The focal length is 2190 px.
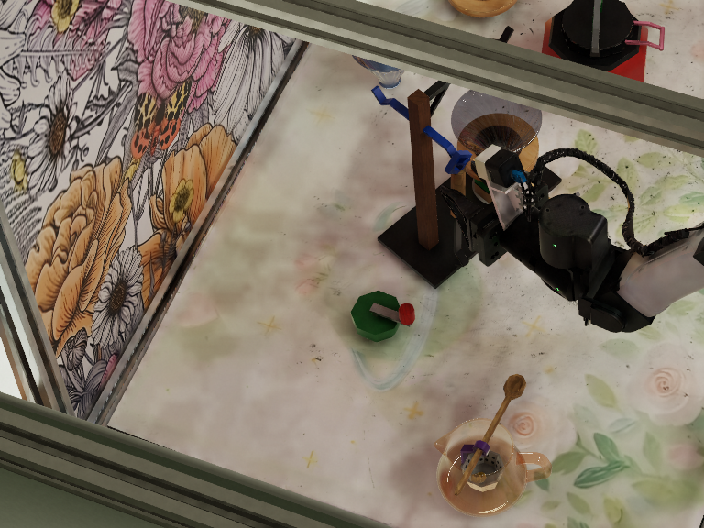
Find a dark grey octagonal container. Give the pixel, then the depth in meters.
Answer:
(591,52), 2.738 meters

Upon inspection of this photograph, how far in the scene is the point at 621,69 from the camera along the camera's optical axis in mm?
2765

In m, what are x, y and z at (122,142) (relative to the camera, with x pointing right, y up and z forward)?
(-0.266, 0.140, 2.535)

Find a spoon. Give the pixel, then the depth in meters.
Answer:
[511, 386], 2.522 meters

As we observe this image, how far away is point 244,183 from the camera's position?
2818mm

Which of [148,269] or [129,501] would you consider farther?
[148,269]

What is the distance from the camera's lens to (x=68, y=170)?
7.916ft

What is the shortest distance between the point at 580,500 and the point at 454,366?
23.4 cm

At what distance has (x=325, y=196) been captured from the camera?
279.8cm

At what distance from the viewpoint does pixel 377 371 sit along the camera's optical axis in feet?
8.699

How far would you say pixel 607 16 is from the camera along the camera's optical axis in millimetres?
2766

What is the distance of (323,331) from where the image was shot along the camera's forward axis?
8.820 feet

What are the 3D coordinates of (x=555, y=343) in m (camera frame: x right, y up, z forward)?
(0.247, -0.096, 2.655)

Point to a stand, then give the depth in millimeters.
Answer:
(421, 244), 2736 millimeters

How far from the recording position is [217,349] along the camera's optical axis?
2.685 m

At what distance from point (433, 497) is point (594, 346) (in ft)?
0.919

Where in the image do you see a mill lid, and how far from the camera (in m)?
(368,311), 2.665 m

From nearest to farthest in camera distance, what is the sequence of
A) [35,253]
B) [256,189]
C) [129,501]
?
[129,501] → [35,253] → [256,189]

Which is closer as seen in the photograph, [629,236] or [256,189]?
[629,236]

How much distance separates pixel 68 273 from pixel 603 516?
675mm

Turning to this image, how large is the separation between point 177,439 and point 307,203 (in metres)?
0.368
